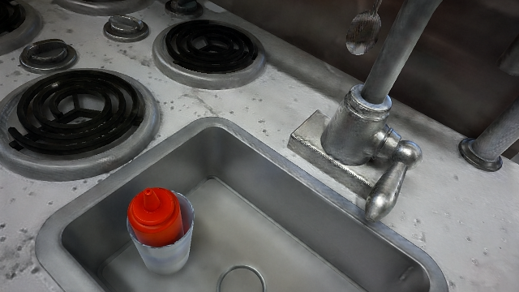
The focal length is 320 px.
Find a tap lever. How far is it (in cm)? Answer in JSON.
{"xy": [376, 207], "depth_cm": 23.3}
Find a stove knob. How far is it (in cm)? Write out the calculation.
Pixel: (123, 24)
Edges: (109, 23), (142, 23)
Apparent size = 142 - 109 = 33 px
Real size ≈ 3.8 cm
Depth = focal length · real size / apparent size = 320 · 3.8 / 33 = 36.8 cm
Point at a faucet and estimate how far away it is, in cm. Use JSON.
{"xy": [418, 12], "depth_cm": 18.9}
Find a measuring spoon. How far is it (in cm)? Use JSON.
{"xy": [360, 27], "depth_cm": 30.8}
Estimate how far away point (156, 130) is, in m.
0.292
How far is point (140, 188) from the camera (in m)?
0.266
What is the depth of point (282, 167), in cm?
28.2
